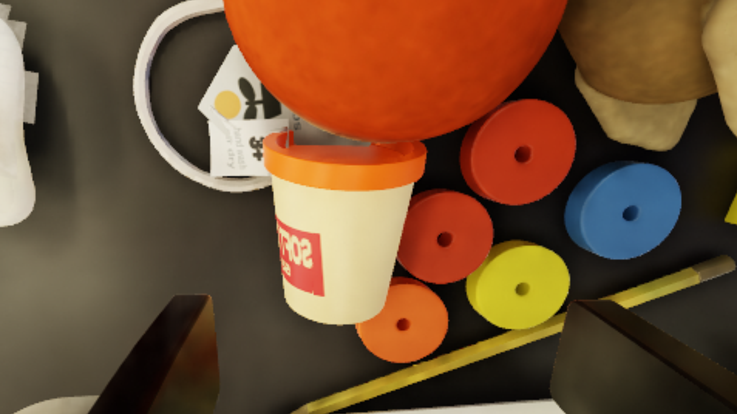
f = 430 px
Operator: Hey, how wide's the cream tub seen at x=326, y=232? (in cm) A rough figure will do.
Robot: 4 centimetres
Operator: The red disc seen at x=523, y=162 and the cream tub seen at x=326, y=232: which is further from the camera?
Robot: the red disc
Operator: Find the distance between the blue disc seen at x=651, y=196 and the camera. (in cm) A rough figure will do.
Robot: 15 centimetres
